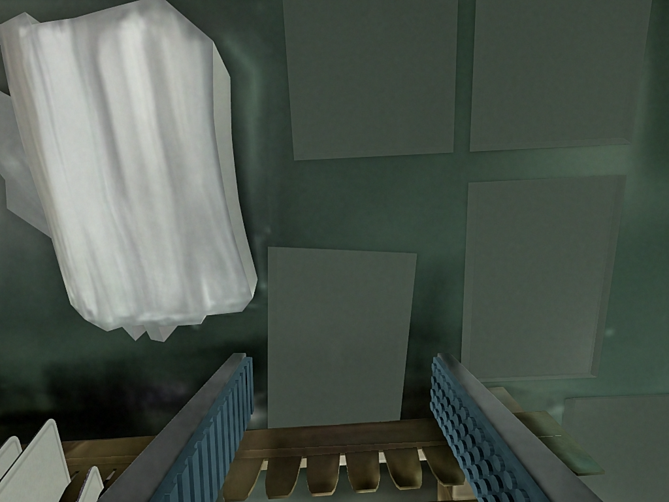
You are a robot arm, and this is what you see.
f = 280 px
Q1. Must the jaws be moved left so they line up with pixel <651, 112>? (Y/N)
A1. N

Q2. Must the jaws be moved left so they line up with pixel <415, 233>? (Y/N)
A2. N

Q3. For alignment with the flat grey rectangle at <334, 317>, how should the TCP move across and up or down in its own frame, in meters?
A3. 0.003 m to the left / 0.020 m up

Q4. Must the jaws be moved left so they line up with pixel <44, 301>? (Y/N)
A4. Y

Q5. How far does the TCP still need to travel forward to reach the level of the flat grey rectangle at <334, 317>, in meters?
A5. approximately 0.012 m

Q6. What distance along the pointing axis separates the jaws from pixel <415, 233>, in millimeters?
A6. approximately 11 mm

